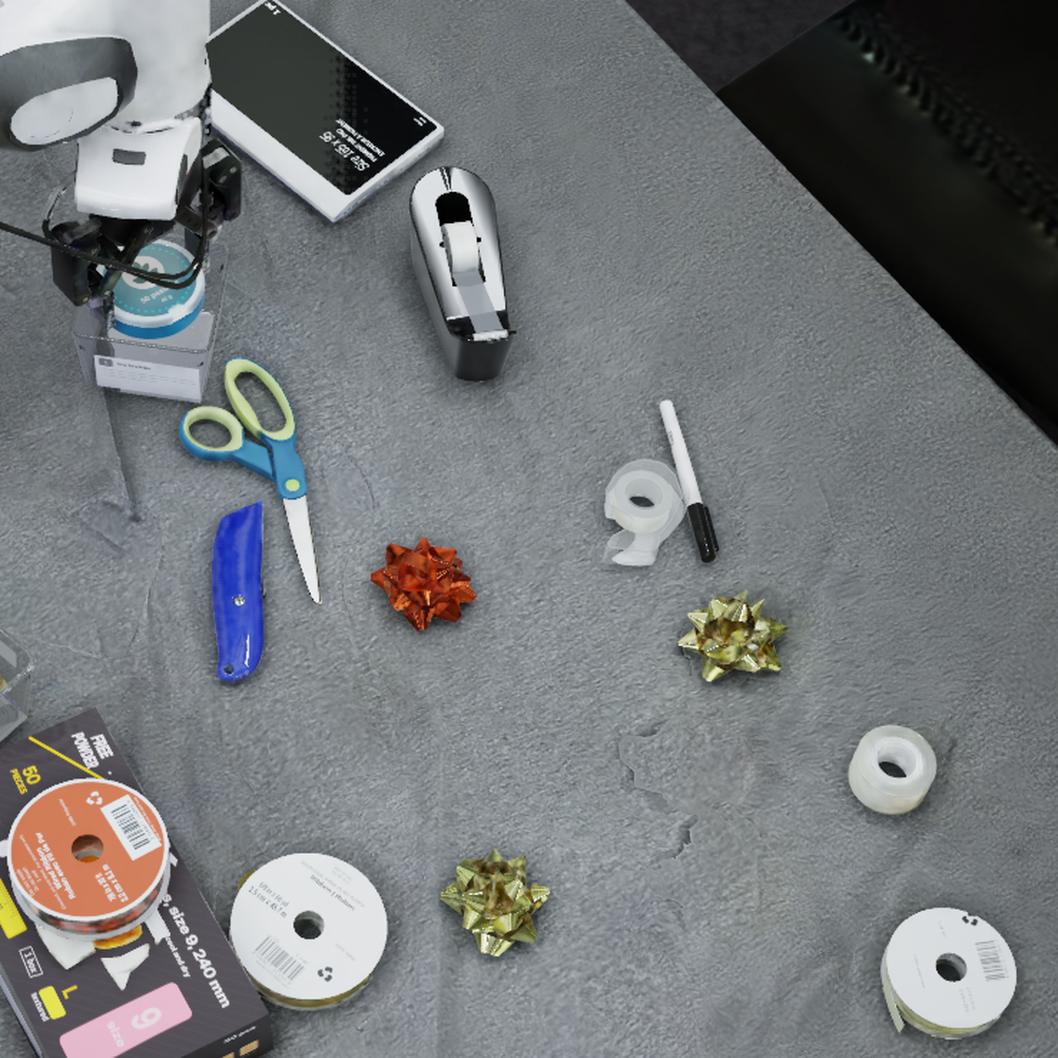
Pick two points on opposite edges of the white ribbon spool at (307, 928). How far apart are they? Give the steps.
Real size ~ 10.1 cm
Endpoints: (307, 853), (307, 1010)
Size in pixels = 1010 - 853 = 157 px
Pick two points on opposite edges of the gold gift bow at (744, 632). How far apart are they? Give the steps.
Real size ~ 7.3 cm
Endpoints: (678, 643), (784, 626)
Size in pixels = sqrt((784 - 678)**2 + (643 - 626)**2) = 107 px
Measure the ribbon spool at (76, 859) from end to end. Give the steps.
Real size ~ 10.0 cm
Endpoints: (7, 859), (170, 859)
Size in pixels = 170 - 7 = 163 px
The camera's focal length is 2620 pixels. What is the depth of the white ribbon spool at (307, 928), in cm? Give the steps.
Depth = focal length * real size / size in pixels = 2620 * 10.1 / 157 = 168.5 cm
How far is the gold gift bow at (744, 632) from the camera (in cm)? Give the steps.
Depth = focal length * real size / size in pixels = 2620 * 7.3 / 107 = 178.7 cm
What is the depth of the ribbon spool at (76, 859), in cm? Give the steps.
Depth = focal length * real size / size in pixels = 2620 * 10.0 / 163 = 160.7 cm
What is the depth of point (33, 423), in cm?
188.5
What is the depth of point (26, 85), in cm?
155.0
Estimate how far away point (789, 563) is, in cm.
184.6
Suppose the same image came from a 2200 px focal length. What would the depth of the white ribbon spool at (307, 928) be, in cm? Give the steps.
Depth = focal length * real size / size in pixels = 2200 * 10.1 / 157 = 141.5 cm
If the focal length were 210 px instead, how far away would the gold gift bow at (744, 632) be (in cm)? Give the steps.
Depth = focal length * real size / size in pixels = 210 * 7.3 / 107 = 14.3 cm
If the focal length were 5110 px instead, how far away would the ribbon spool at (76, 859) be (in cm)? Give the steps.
Depth = focal length * real size / size in pixels = 5110 * 10.0 / 163 = 313.5 cm
